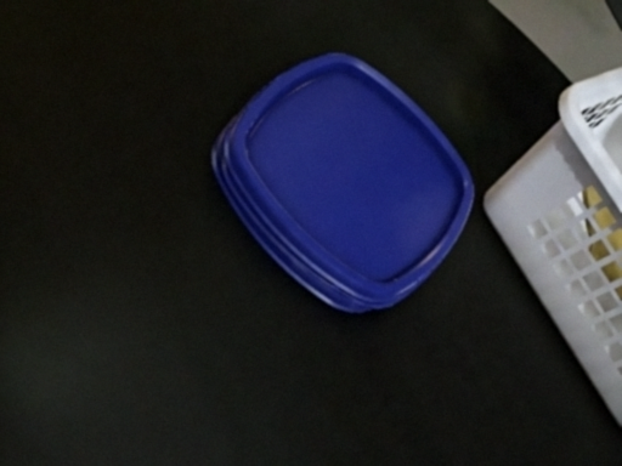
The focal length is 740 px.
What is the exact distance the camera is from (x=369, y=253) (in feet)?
1.640

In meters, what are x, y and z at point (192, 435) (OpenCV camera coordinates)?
(-0.067, 0.114, 0.418)

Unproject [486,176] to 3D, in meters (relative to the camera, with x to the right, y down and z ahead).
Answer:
(0.148, -0.048, 0.622)

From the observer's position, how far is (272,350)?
463mm

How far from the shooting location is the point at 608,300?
0.620 metres

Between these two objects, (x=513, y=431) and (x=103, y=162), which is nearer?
(x=103, y=162)

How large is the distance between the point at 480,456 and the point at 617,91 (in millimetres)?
292

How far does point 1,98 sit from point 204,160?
0.131 metres

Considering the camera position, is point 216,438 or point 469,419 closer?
point 216,438

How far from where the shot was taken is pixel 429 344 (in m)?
0.520

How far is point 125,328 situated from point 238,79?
0.213 meters

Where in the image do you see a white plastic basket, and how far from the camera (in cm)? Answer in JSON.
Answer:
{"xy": [558, 176], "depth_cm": 53.1}

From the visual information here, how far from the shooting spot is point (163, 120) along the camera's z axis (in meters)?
0.500

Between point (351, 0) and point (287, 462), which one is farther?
point (351, 0)

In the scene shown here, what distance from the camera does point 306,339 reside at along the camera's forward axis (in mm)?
477

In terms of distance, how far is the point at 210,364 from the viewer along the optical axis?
0.441 meters

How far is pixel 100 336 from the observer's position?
0.418 meters

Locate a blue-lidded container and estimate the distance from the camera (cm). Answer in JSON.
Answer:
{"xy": [304, 162], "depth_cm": 50.8}

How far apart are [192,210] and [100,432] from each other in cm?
15.2
